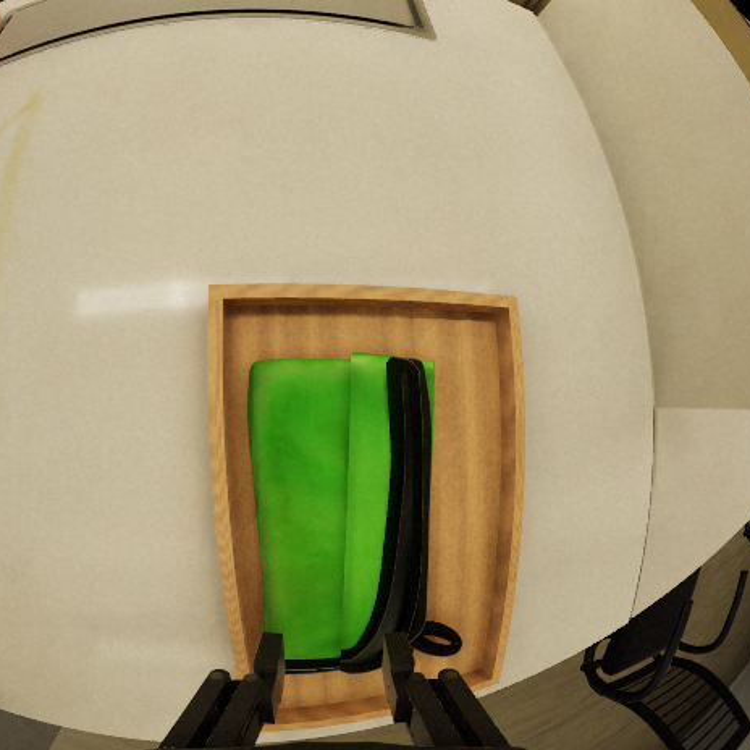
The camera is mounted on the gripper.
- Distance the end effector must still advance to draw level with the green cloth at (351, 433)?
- Looking down the gripper's axis, the fingertips are behind the green cloth at (351, 433) by 9.4 cm.
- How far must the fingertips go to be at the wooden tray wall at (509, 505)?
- The wooden tray wall at (509, 505) is located 16.3 cm from the end effector's fingertips.
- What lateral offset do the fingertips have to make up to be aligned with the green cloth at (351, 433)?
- To line the gripper up with the green cloth at (351, 433), it needs to move 1.0 cm to the right.
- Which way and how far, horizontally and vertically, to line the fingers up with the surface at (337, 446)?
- For a straight-on approach to the surface at (337, 446), shift the end effector 0.2 cm to the right and 6.4 cm up.
